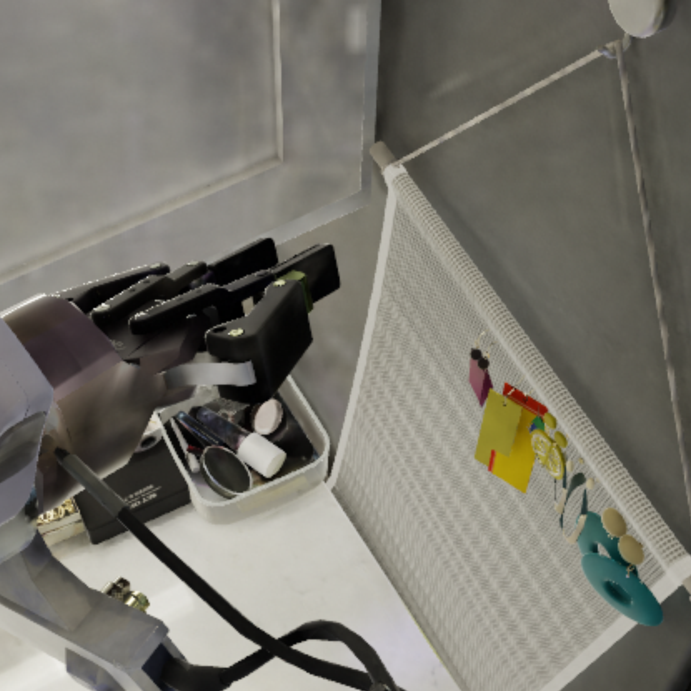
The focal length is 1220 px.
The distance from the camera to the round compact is 4.1 ft.
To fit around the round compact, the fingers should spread 0.2 ft.
